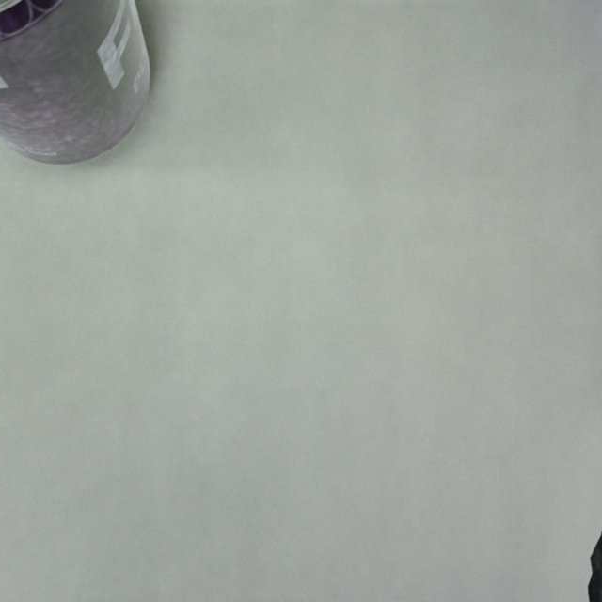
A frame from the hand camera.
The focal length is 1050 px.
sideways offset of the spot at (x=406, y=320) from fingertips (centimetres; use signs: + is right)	+8.4
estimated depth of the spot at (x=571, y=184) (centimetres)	33.5
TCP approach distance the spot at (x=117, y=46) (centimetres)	17.8
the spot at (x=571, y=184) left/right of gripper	right
